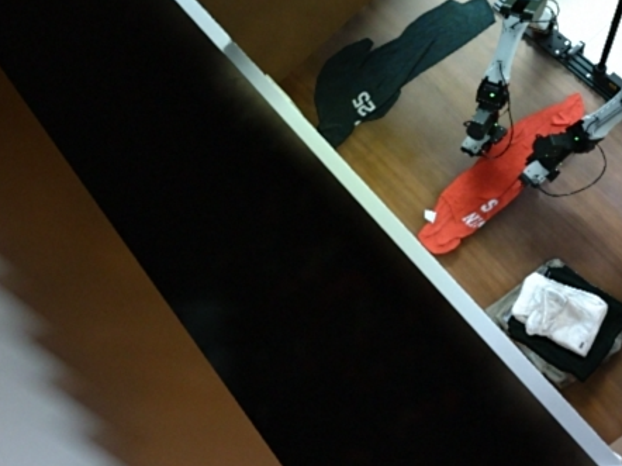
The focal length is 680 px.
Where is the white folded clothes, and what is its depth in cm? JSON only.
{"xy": [562, 304], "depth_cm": 197.5}
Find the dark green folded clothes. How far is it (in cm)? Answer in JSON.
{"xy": [598, 352], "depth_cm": 193.7}
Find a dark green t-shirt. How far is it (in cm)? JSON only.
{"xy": [366, 93], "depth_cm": 238.2}
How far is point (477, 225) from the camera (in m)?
2.144
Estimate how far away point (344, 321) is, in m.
3.008
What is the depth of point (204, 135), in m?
3.433
